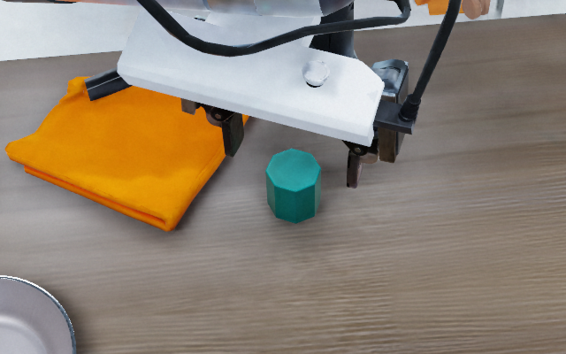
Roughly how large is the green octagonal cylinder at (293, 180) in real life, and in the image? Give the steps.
True size: about 5.5 cm
Edge pixels: (293, 148), (293, 222)
Apparent size = 222 - 148 = 74 px
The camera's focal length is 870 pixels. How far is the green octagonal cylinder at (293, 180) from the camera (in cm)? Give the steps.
Depth = focal length * true size / apparent size = 870 * 5.5 / 74 = 64.7 cm
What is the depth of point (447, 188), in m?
0.665
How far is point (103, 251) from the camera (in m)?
0.637
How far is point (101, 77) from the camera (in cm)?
71.6
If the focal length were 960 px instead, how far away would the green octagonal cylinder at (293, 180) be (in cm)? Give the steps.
Depth = focal length * true size / apparent size = 960 * 5.5 / 74 = 71.4 cm
